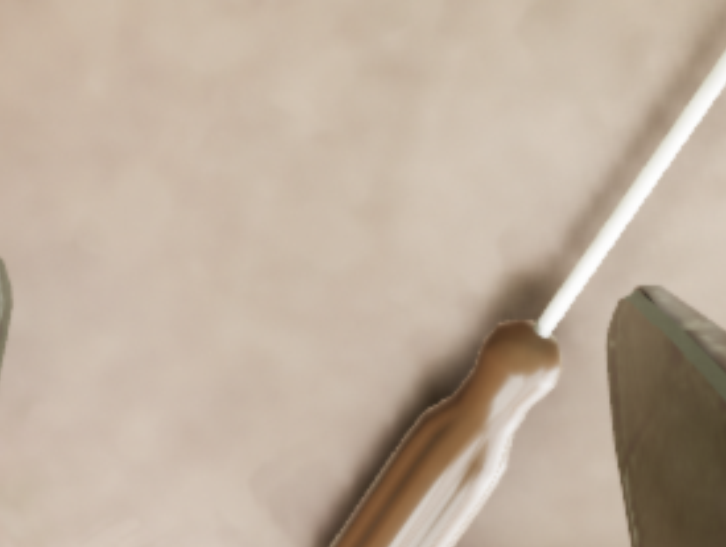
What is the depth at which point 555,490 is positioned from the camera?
231 mm

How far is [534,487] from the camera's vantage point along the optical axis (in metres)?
0.23

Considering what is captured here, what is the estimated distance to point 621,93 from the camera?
20.2 cm

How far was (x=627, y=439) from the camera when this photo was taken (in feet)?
0.47

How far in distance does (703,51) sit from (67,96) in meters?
0.11

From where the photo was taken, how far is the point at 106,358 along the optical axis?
0.729 feet

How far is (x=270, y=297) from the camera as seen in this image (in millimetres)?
217

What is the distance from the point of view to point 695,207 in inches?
8.25

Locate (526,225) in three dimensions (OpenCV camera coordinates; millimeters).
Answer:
(28, -8, 211)

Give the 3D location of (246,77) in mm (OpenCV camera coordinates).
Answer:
(-20, -33, 202)

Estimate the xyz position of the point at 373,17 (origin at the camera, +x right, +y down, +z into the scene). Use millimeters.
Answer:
(2, -43, 197)

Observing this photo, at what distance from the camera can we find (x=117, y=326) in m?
0.22

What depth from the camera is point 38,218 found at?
0.21 m

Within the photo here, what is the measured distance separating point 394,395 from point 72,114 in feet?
0.25
